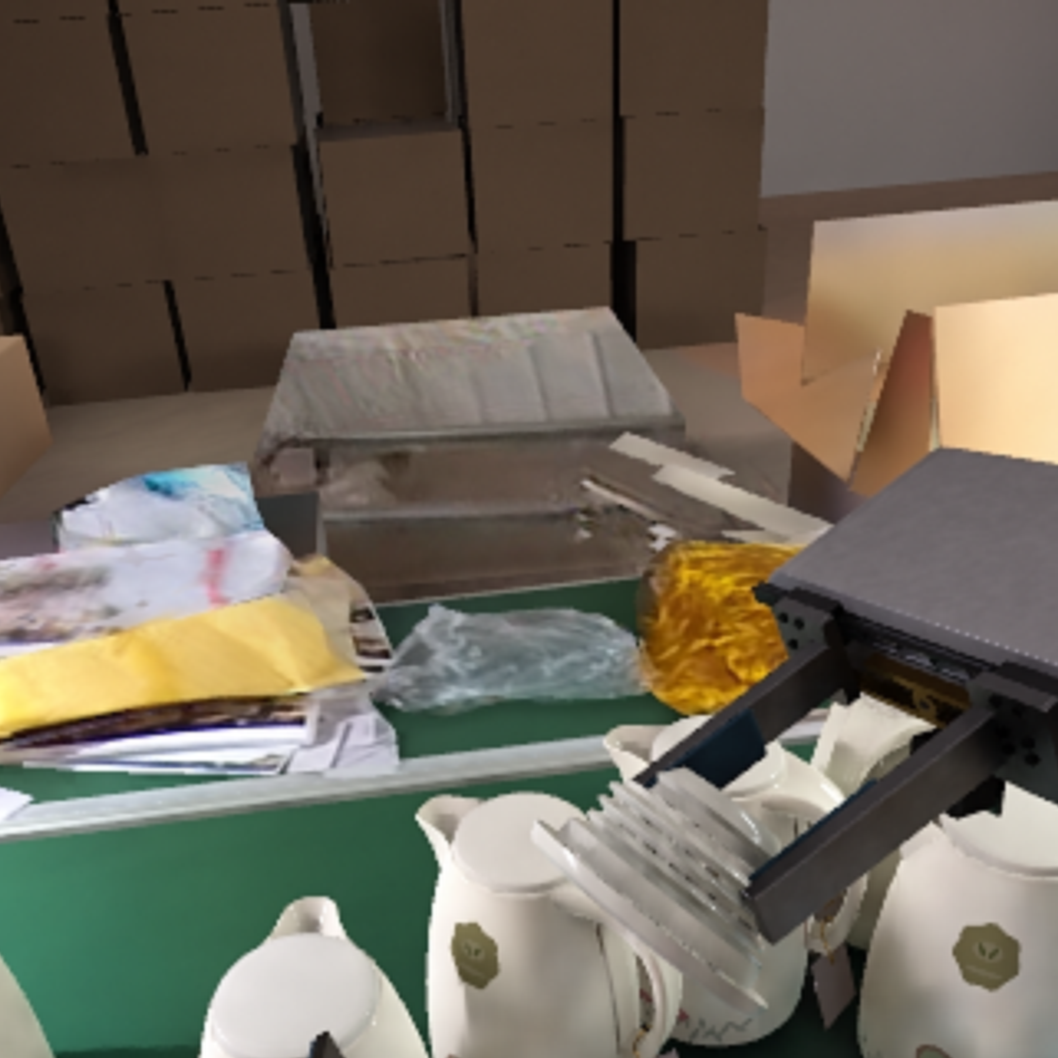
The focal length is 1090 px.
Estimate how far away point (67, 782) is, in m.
1.083
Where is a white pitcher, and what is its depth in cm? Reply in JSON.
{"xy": [997, 944], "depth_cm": 61.7}
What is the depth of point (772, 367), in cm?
185.2
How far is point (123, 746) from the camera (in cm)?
109.1
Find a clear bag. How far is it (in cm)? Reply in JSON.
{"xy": [565, 664], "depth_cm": 115.6}
